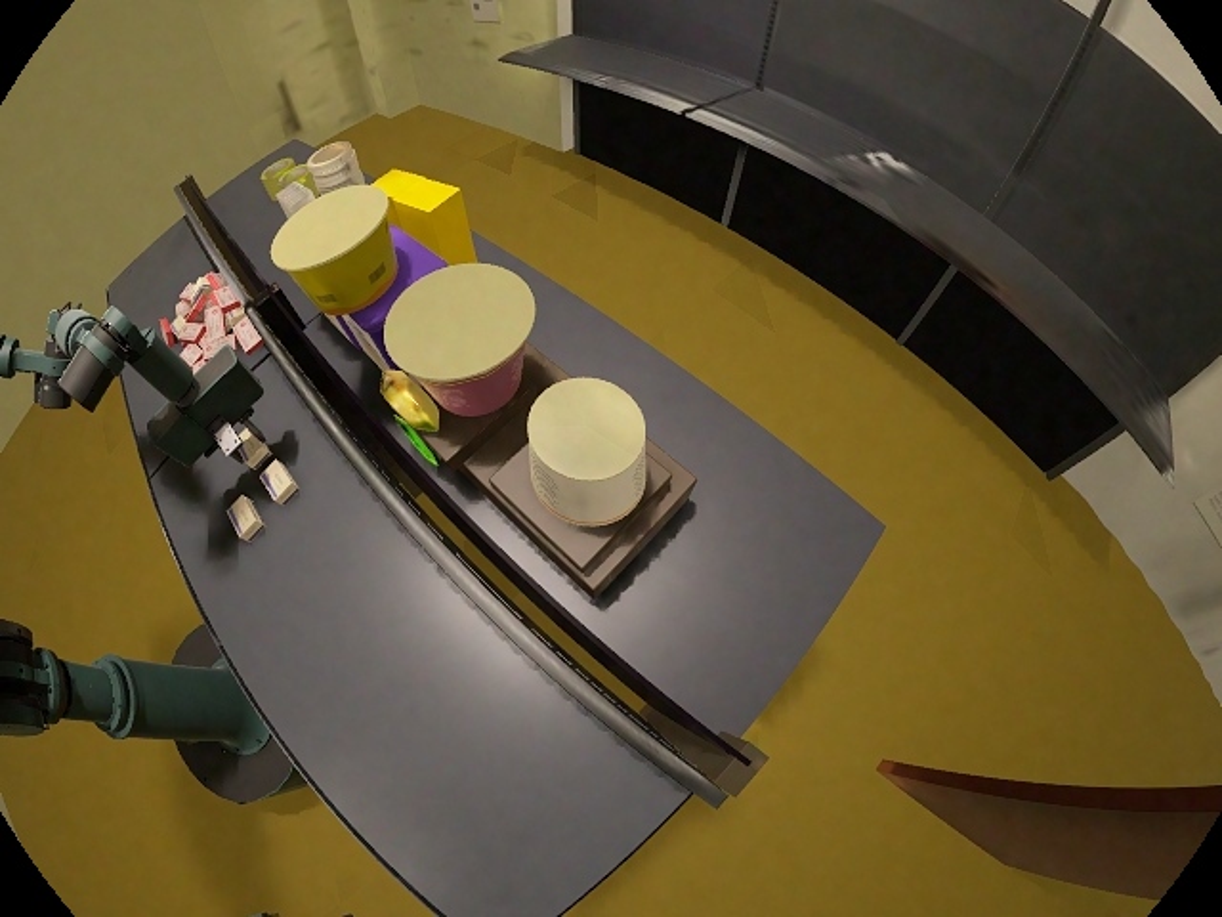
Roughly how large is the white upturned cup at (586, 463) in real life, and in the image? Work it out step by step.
Physical size ≈ 14.3 cm
Endpoints: (586, 378), (586, 525)
Apparent size = 525 - 378 = 147 px
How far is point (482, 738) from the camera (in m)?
0.467
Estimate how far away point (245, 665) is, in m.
0.474
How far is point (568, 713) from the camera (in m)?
0.484
